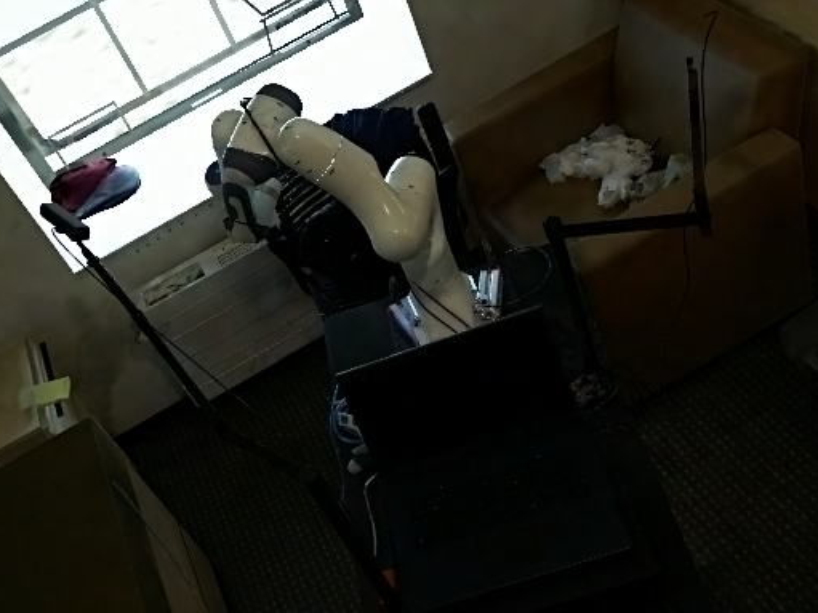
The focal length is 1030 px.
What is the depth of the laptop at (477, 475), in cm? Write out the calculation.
True size ~ 44.4 cm
Endpoints: (432, 341), (517, 590)
Apparent size = sqrt((517 - 432)**2 + (590 - 341)**2) = 263 px
Depth = focal length * true size / apparent size = 1030 * 44.4 / 263 = 173.9 cm
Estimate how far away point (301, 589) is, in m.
2.80
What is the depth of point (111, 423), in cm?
333.9
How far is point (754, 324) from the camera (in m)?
2.77
